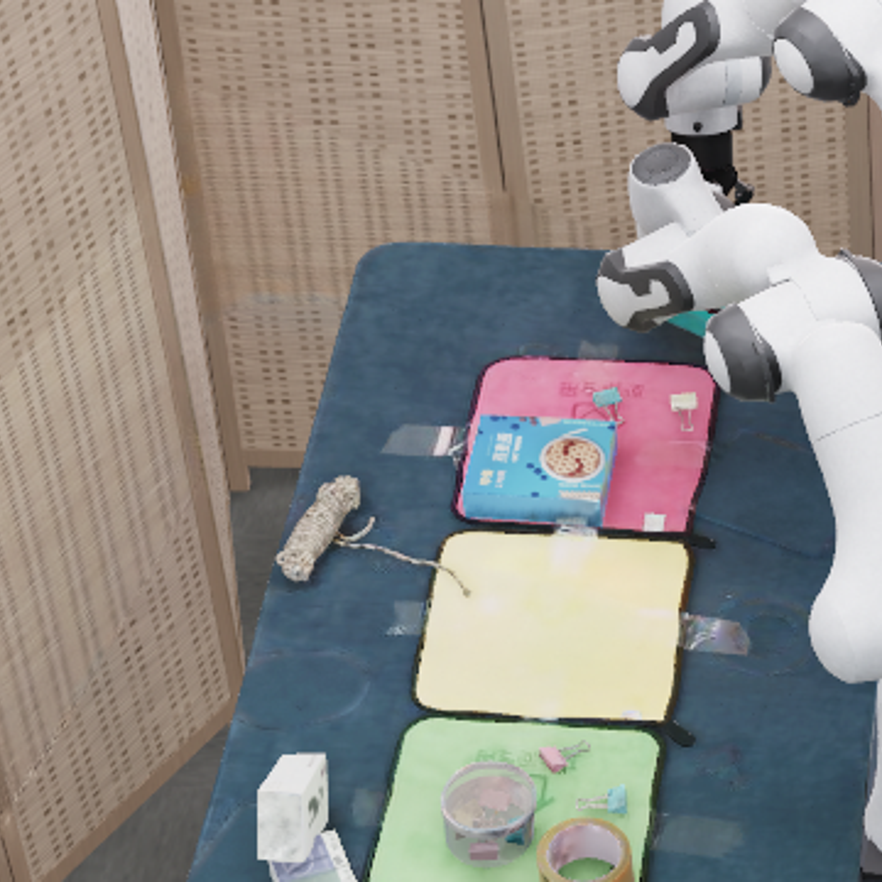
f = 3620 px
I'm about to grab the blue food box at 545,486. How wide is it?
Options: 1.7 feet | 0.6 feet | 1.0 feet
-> 0.6 feet
